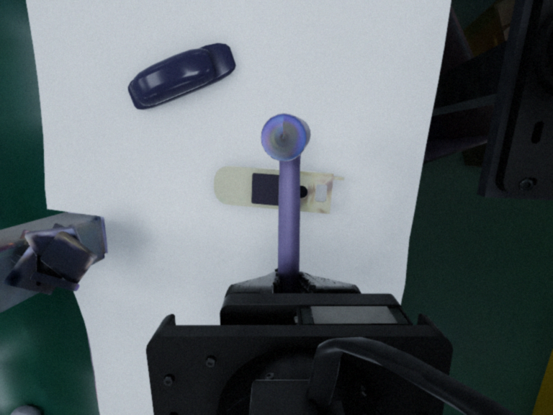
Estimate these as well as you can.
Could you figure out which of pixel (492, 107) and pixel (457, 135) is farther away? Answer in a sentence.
It would be pixel (457, 135).
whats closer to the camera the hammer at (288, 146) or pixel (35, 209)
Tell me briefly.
Going with the hammer at (288, 146).
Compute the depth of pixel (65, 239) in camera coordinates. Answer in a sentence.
I'd estimate 19.0 centimeters.
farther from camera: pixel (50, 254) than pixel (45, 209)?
No
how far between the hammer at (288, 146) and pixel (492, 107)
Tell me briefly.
Best guess: 58.1 centimeters.
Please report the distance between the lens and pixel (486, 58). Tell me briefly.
26.8 centimeters, roughly.
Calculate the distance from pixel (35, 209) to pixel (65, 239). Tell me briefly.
Roughly 16.1 centimeters in a straight line.
